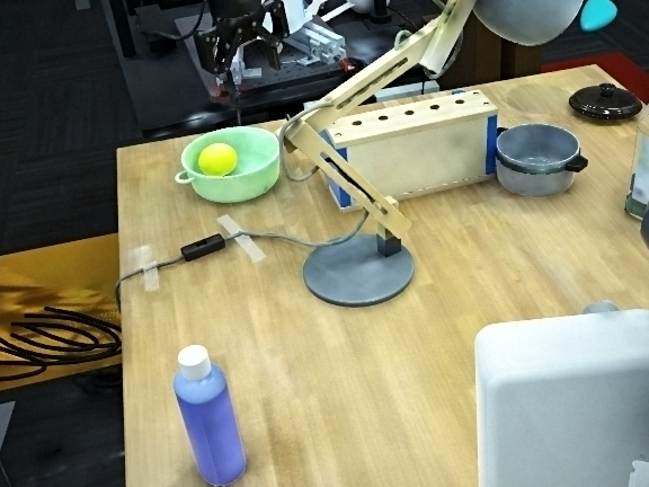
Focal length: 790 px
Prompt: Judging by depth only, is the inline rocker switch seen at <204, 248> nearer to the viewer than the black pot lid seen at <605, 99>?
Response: Yes.

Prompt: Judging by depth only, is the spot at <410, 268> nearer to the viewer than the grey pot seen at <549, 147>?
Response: Yes.

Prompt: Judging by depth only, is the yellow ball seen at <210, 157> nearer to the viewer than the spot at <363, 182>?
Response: No.

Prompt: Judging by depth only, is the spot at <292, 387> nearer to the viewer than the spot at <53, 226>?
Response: Yes.

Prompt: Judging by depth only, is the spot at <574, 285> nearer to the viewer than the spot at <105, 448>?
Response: Yes.

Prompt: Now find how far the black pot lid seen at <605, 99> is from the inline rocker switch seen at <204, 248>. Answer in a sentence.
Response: The actual distance between the inline rocker switch seen at <204, 248> and the black pot lid seen at <605, 99> is close to 72.9 cm.

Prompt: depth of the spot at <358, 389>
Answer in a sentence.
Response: In camera coordinates, the spot at <358, 389> has a depth of 89.4 cm.

